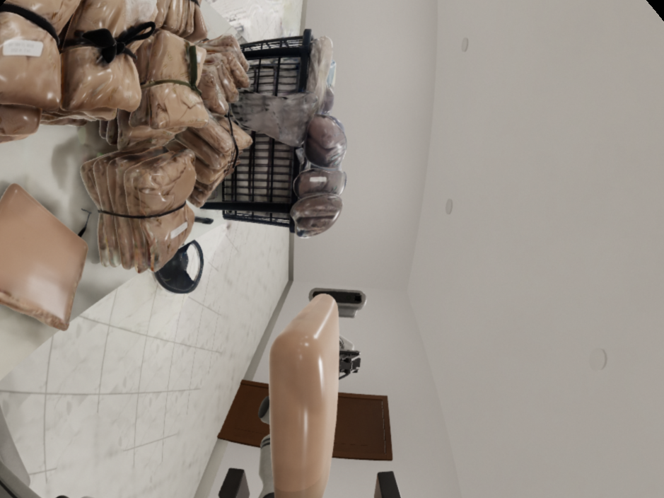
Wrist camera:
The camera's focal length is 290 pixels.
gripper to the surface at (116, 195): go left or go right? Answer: Left for the surface at (116, 195).
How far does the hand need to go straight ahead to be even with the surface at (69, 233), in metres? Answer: 0.209 metres forward.
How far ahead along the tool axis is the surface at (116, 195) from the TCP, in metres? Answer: Close to 0.261 metres.
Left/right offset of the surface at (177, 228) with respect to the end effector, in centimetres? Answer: 22.6 centimetres left, more or less.
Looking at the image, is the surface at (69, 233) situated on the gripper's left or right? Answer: It's left for the surface at (69, 233).
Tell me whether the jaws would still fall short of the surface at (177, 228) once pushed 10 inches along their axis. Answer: yes
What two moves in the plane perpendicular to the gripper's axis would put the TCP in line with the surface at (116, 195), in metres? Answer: Go 0.298 metres left and 0.181 metres up.
